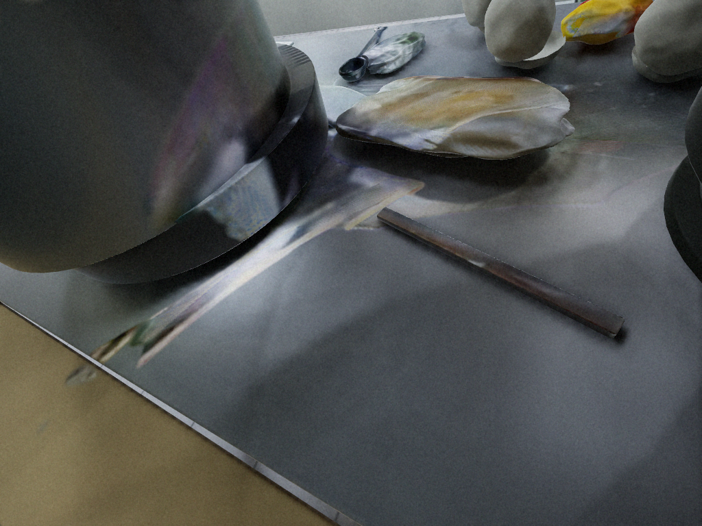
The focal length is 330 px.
Input: What is the distance between the camera and the dark ladle at pixel (x=359, y=65)?
Output: about 54 cm
Input: Does the long thin stick at pixel (x=521, y=283) sit beyond the 62 cm mark from the camera?
Output: no
Input: Looking from the camera, how much further away is the surface at (x=573, y=284) than the surface at (x=538, y=485)?
Output: about 6 cm
Input: Depth reading at the surface at (x=204, y=342)?
Output: about 32 cm
Input: Give an estimate of the distance between the long thin stick at pixel (x=521, y=283) and the dark ladle at pixel (x=359, y=65).
Output: about 46 cm
Input: What distance separates the surface at (x=133, y=248) from the camera?
Output: about 31 cm
Input: What's the spatial distance between the surface at (x=330, y=477) and the surface at (x=354, y=196)?
Output: about 27 cm
